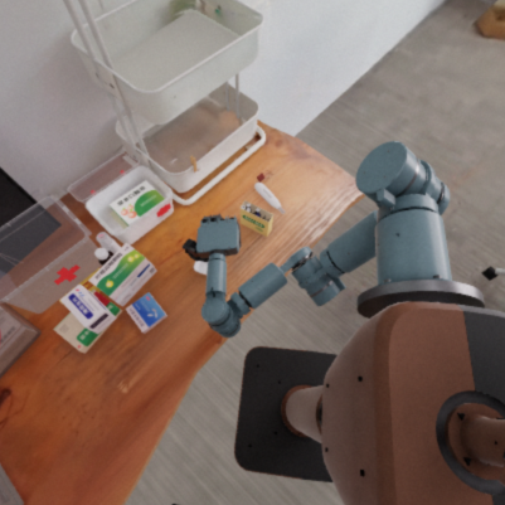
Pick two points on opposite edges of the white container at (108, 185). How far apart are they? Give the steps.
Real span ≈ 22.5 cm
Edge pixels: (98, 221), (151, 171)
Span in the image = √((151 − 98)² + (221 − 171)²) = 73 px
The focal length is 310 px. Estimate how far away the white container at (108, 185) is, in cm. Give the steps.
Distance = focal length × real span ÷ span in the image = 310 × 22.5 ÷ 73 = 95.5 cm
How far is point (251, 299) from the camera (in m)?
0.706
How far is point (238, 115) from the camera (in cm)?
112.5
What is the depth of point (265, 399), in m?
1.239
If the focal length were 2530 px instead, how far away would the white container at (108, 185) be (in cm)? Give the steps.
Distance = focal length × real span ÷ span in the image = 2530 × 22.5 ÷ 73 = 779.8 cm
